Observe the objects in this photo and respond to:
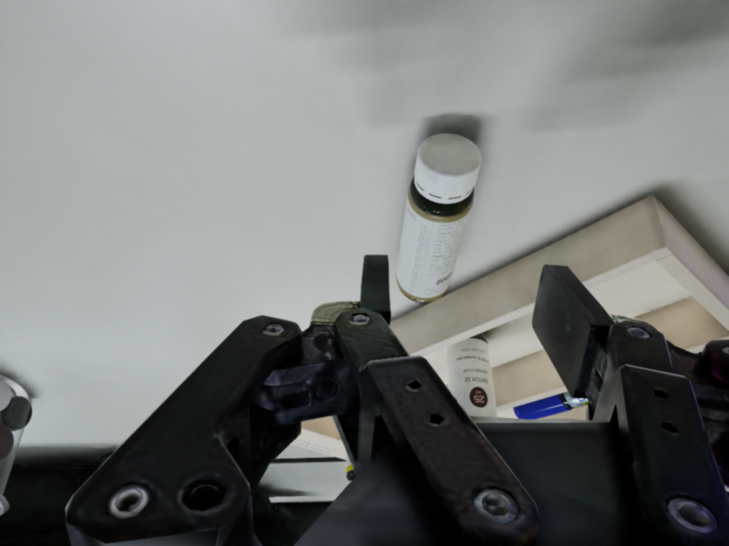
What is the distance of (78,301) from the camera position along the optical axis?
0.290m

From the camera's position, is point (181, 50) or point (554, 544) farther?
point (181, 50)

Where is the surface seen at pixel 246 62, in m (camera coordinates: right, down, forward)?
(-0.037, -0.066, 0.171)

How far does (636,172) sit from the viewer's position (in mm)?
209

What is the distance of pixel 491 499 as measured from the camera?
7.1 cm

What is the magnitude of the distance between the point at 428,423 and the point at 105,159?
0.572 ft

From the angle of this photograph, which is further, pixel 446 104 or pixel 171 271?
pixel 171 271

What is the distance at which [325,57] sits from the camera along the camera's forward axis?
0.558ft

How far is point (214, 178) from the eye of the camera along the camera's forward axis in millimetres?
214

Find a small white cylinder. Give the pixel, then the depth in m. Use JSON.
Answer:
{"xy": [436, 242], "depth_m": 0.206}

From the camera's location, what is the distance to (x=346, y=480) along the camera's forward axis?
58.9cm

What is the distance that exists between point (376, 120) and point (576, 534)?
5.76 inches

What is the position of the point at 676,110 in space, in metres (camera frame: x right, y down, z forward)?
(0.105, -0.055, 0.185)

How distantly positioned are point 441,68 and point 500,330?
174 millimetres

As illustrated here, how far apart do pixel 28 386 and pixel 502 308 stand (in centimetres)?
33.3

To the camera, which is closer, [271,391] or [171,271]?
[271,391]

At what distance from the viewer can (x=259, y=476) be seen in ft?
0.366

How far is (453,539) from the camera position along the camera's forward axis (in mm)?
71
